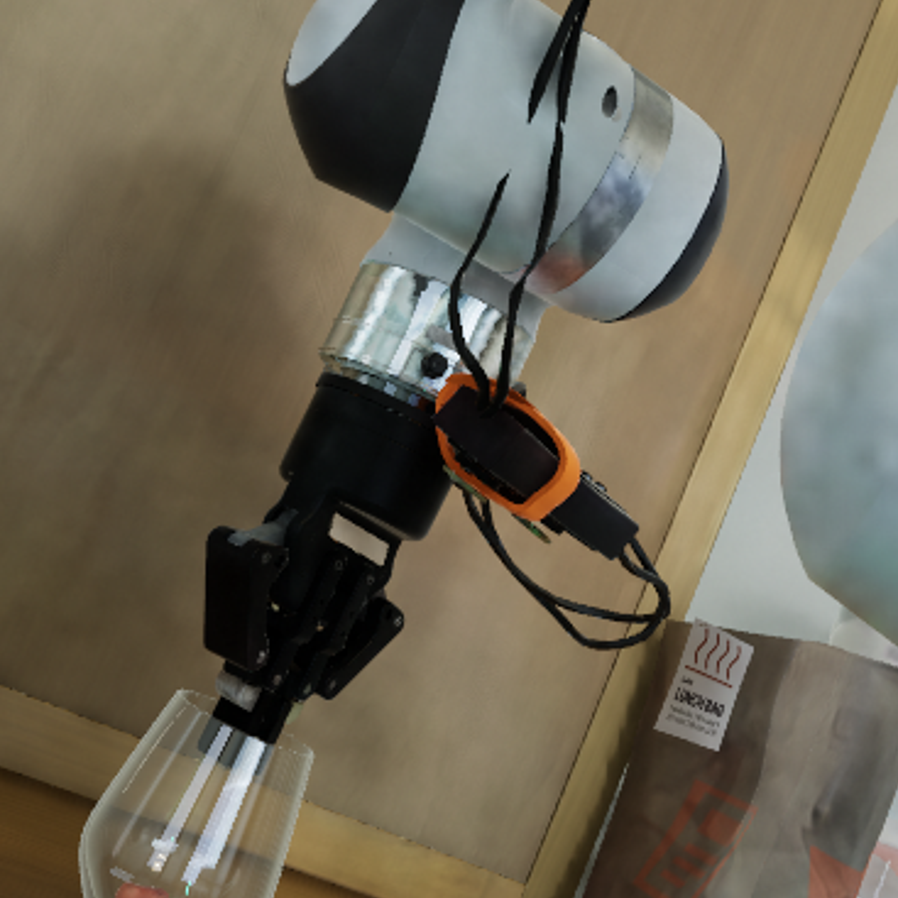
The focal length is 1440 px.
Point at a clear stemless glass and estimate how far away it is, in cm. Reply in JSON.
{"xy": [228, 789], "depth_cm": 61.5}
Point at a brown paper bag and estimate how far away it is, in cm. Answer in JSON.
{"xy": [693, 850], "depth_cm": 90.9}
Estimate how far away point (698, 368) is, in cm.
104.6
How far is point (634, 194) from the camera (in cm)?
53.9
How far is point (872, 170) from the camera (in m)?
1.180
